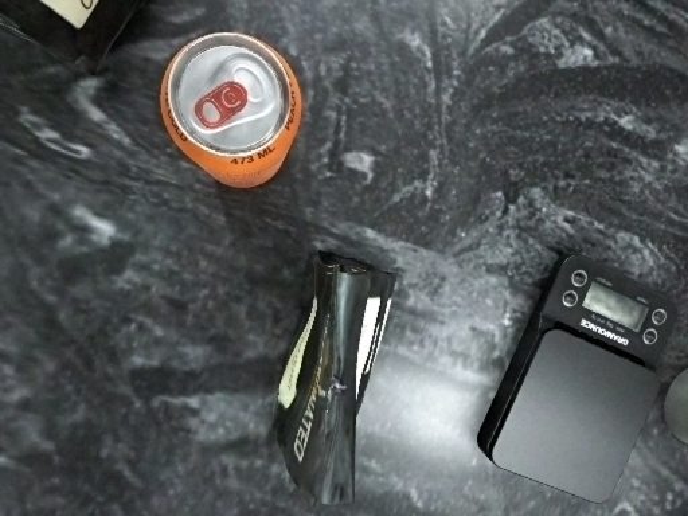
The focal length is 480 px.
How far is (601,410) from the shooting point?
0.41 meters

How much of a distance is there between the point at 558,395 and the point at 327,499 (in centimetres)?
24.5

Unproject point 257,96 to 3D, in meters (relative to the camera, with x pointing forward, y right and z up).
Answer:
(0.221, -0.040, 0.075)

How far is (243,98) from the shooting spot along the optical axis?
0.22m

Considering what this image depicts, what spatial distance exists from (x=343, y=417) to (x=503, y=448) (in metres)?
0.21

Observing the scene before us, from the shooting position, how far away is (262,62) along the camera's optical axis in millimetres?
220

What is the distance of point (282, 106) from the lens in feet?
0.74

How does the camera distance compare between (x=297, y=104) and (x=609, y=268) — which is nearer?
(x=297, y=104)

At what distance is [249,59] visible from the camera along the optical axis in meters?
0.22

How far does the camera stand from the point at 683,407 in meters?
0.44

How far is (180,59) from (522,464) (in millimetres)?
394

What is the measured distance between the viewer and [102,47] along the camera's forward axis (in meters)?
0.32

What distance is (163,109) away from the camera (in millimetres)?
222

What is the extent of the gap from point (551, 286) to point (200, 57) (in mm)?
332

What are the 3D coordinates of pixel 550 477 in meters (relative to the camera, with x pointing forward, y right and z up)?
(0.410, 0.177, -0.188)

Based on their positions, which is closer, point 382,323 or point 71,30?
point 71,30

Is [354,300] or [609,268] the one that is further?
[609,268]
